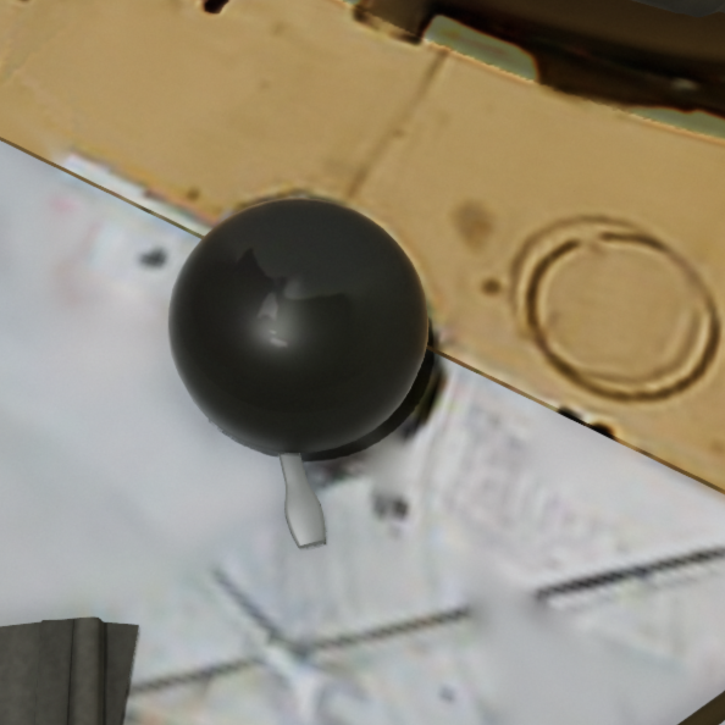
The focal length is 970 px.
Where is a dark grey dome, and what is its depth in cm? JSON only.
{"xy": [320, 319], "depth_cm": 26.9}
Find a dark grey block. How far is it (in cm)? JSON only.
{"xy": [59, 676], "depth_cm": 25.7}
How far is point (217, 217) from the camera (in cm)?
32.4
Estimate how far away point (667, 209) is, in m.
0.33
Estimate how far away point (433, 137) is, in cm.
33.8
